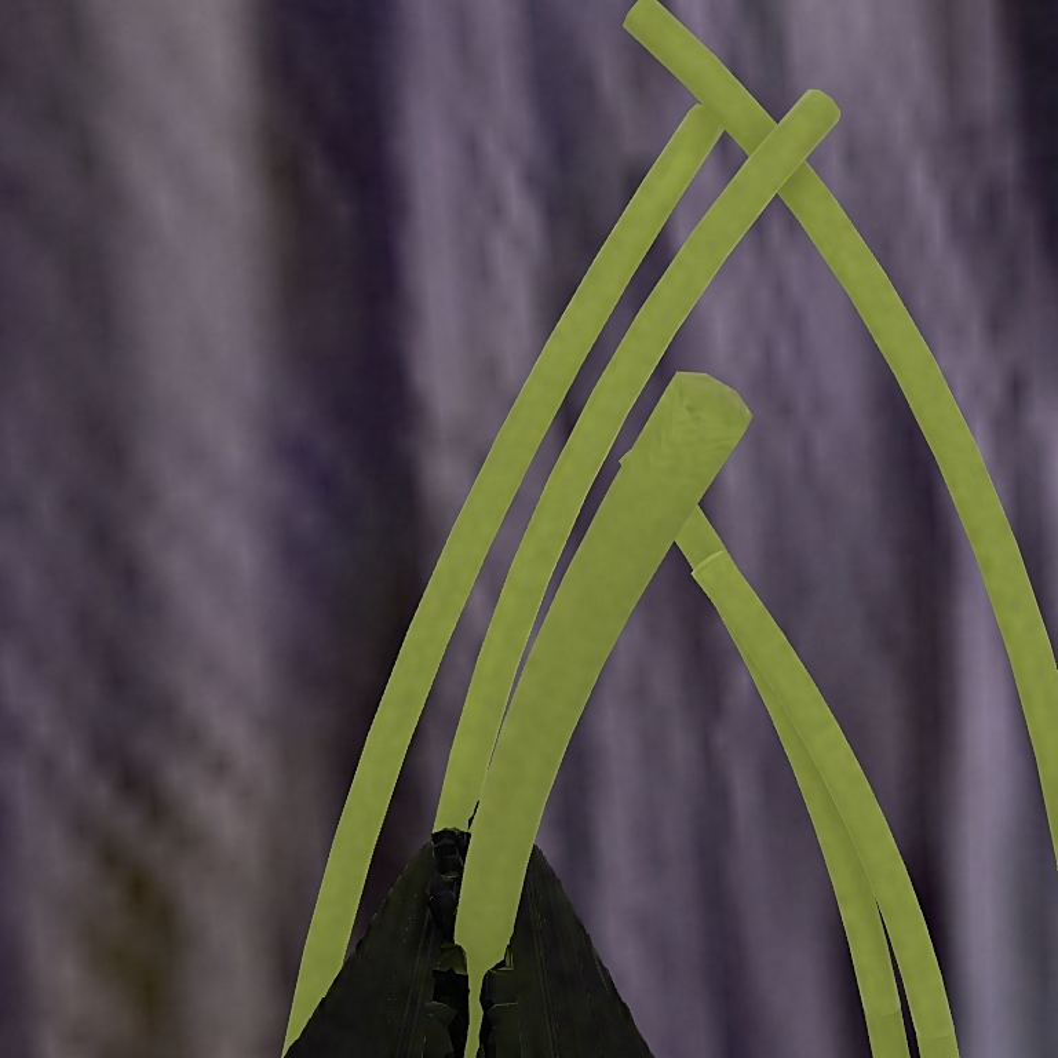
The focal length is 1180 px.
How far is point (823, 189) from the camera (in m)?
0.108
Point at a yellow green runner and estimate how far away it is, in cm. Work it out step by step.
Location: (324, 945)
Opposite edges: (303, 952), (687, 111)
Size in the image = √((687 - 303)² + (952 - 111)²) = 925 px
Real size ≈ 8.4 cm
Depth = focal length × real size / size in the image = 1180 × 8.4 / 925 = 10.7 cm
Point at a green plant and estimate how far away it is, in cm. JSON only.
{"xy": [710, 413], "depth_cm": 4.8}
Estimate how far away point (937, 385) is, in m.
0.105
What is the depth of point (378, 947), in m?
0.074
